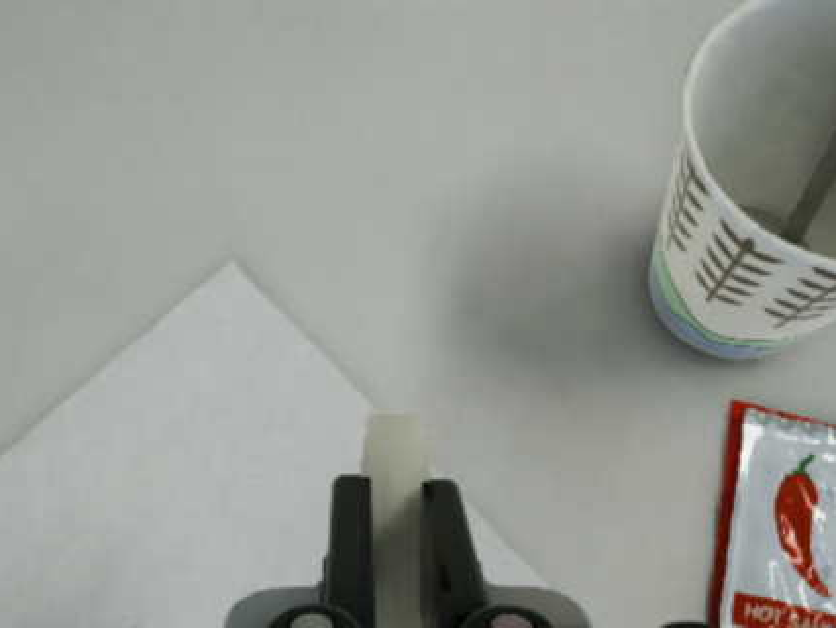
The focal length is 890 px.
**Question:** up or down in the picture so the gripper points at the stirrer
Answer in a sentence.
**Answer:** Shift up.

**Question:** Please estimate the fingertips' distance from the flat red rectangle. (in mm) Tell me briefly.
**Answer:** Around 202 mm, I'd say.

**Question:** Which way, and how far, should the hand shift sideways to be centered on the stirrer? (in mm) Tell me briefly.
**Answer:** Probably 142 mm right.

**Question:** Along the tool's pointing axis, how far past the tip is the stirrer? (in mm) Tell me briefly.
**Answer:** 159 mm along the approach axis.

